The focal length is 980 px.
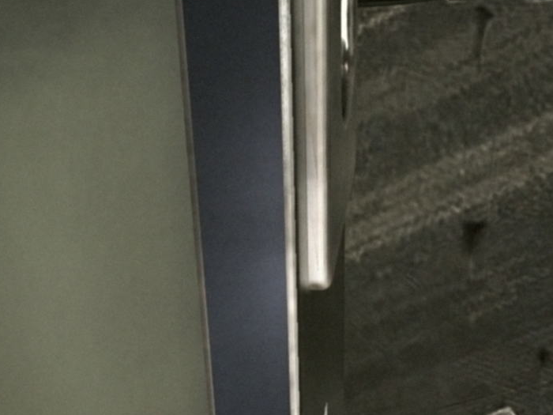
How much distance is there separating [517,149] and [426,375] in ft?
0.996

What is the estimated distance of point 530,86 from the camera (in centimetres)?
92.1

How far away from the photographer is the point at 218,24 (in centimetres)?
14.5

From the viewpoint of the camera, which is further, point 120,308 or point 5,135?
point 120,308

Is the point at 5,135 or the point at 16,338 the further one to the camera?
the point at 16,338

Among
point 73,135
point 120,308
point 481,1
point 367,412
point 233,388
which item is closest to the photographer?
point 233,388

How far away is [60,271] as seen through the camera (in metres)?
0.266

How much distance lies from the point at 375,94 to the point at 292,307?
799 mm

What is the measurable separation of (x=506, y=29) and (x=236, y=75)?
793mm

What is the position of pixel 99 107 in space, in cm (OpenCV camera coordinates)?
(-4.3, -2.4, 23.9)

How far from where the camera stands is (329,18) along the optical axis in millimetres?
157

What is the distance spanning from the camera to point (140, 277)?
263mm

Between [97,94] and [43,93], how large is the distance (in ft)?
0.044

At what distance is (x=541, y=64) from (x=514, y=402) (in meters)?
0.415

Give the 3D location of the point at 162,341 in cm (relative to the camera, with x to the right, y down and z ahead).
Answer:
(-3.1, 3.7, 27.3)

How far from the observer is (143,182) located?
24.8cm

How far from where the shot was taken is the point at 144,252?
0.259 metres

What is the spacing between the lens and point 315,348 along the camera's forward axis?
200 mm

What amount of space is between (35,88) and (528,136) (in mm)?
772

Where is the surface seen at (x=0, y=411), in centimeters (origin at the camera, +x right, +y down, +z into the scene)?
(-8.1, 6.0, 29.7)

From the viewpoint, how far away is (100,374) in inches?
11.13

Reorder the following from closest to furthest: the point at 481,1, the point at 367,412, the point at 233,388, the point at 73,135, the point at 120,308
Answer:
1. the point at 233,388
2. the point at 73,135
3. the point at 120,308
4. the point at 481,1
5. the point at 367,412
